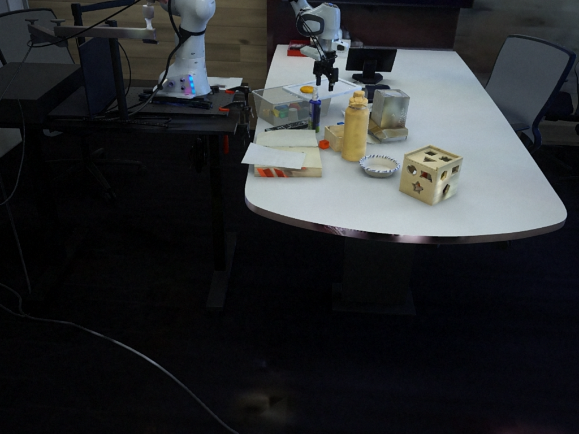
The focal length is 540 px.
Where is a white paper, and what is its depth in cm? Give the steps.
Location: (277, 160)
Edge pixels: (246, 152), (304, 158)
Apparent size = sqrt((304 - 246)^2 + (158 - 152)^2) = 58 px
Real size: about 21.6 cm
Depth = focal length * real size / apparent size = 540 * 21.6 / 58 = 201.1 cm
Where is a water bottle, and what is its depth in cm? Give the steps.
Location: (350, 146)
Edge pixels: (353, 161), (357, 108)
Apparent size = sqrt((357 - 353)^2 + (161 - 108)^2) = 53 px
Real size: about 20.7 cm
Depth = focal length * real size / apparent size = 540 * 20.7 / 53 = 210.9 cm
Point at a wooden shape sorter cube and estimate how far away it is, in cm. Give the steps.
Location: (436, 156)
Edge pixels: (402, 169), (458, 180)
Apparent size = sqrt((458 - 402)^2 + (180 - 169)^2) = 57 px
Real size: about 19.5 cm
Depth = focal length * real size / apparent size = 540 * 19.5 / 57 = 184.7 cm
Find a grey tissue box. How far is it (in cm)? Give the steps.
Location: (392, 100)
Edge pixels: (387, 127), (392, 89)
Apparent size = sqrt((392 - 387)^2 + (127 - 89)^2) = 38 px
Real size: about 16.7 cm
Depth = focal length * real size / apparent size = 540 * 16.7 / 38 = 237.3 cm
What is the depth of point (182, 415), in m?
1.933
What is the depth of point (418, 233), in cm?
162.3
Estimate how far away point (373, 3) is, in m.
3.435
